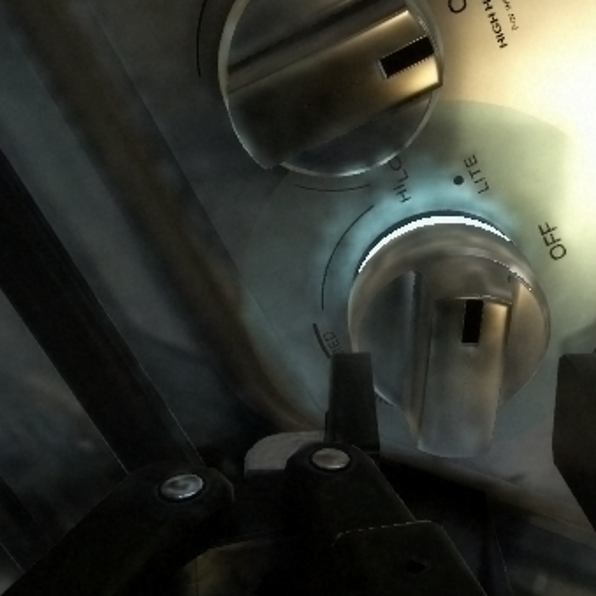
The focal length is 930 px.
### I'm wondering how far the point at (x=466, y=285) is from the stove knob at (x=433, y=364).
About 1.7 centimetres

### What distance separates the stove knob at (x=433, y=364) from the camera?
About 18.1 centimetres

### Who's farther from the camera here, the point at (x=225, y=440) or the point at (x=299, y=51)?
The point at (x=225, y=440)

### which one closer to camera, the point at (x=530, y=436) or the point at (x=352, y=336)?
The point at (x=352, y=336)

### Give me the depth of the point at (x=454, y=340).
About 17.8 centimetres

